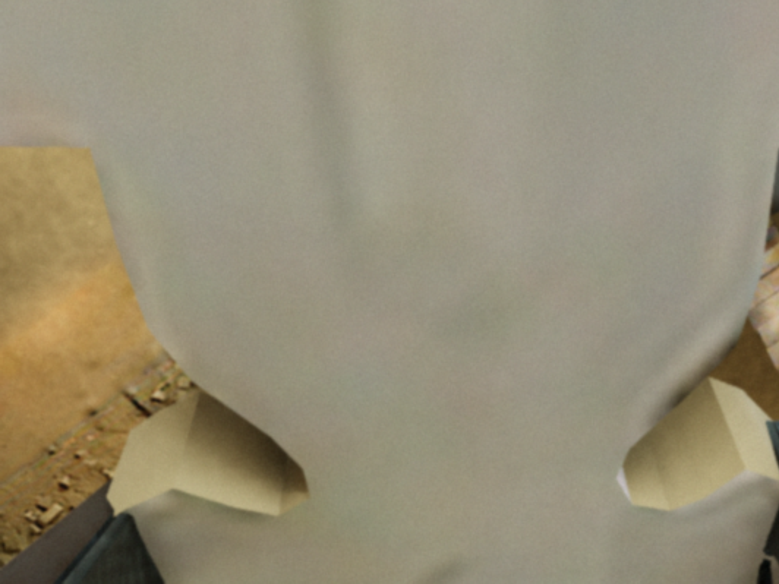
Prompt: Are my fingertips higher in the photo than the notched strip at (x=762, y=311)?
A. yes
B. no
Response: B.

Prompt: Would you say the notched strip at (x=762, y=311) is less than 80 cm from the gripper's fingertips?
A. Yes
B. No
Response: A.

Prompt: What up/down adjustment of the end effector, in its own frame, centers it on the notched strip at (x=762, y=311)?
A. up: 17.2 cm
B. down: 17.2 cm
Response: B.

